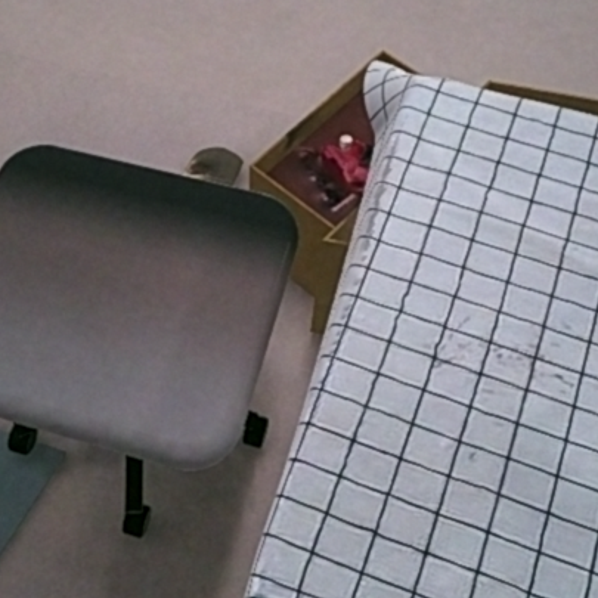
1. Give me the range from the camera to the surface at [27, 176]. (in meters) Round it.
about 1.3 meters
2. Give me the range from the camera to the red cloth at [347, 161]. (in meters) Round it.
about 1.6 meters
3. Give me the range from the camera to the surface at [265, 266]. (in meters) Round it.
about 1.3 meters
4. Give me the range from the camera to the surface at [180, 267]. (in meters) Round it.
about 1.3 meters
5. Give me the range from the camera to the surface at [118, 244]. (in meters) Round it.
about 1.3 meters
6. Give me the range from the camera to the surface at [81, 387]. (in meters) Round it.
about 1.2 meters
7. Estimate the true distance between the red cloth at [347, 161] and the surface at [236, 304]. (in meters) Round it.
about 0.5 meters
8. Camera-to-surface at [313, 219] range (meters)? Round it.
about 1.5 meters
